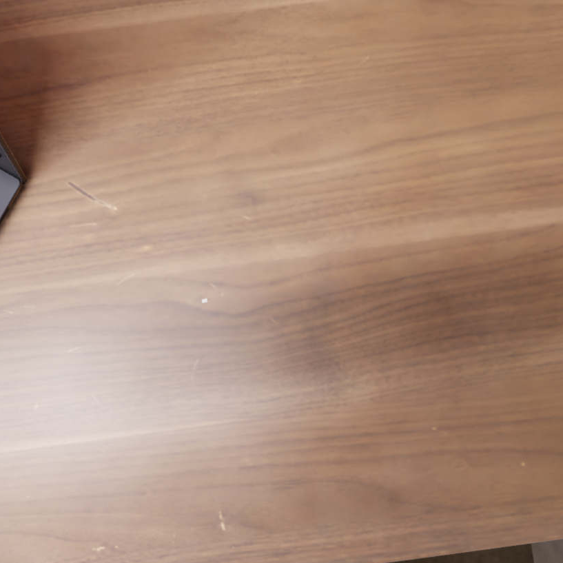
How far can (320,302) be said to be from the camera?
47.8 centimetres

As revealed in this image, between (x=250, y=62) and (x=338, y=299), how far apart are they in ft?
0.575

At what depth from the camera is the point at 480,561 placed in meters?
1.365

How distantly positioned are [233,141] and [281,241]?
0.252ft

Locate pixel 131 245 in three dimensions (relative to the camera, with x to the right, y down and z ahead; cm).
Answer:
(-10.3, -2.5, 46.9)

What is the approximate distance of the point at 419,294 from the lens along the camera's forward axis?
1.584 feet

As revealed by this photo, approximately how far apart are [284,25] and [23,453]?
13.57 inches

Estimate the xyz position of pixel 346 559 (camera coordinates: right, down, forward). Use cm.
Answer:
(4.4, 18.9, 47.5)

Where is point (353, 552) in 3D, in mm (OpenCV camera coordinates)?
(49, 184, 476)

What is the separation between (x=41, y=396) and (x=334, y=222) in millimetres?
234

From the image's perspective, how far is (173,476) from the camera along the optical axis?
18.42 inches

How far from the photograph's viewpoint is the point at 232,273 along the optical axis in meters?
0.474

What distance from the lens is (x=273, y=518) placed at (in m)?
0.472

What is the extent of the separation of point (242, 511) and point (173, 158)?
24.6 centimetres

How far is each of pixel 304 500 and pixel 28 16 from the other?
0.384 metres

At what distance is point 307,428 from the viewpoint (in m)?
0.475

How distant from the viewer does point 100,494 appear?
0.464 m

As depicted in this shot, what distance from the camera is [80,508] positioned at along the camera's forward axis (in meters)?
0.463
